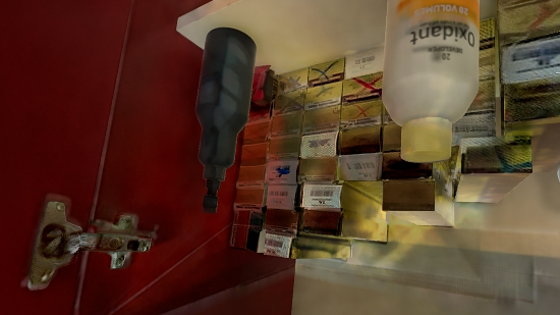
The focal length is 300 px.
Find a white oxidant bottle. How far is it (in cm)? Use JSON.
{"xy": [431, 36], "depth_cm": 20.1}
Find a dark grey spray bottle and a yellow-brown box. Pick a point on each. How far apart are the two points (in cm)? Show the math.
Dark grey spray bottle: pixel (217, 103), depth ~ 30.3 cm
Yellow-brown box: pixel (557, 118), depth ~ 19.9 cm
Offset in the image plane ~ 25.2 cm
Depth offset = 30.3 - 19.9 = 10.4 cm
Total distance = sqrt(offset in the image plane**2 + depth offset**2) = sqrt(25.2**2 + 10.4**2) = 27.3 cm
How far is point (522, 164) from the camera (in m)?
0.229
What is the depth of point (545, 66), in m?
0.204
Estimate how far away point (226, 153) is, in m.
0.311
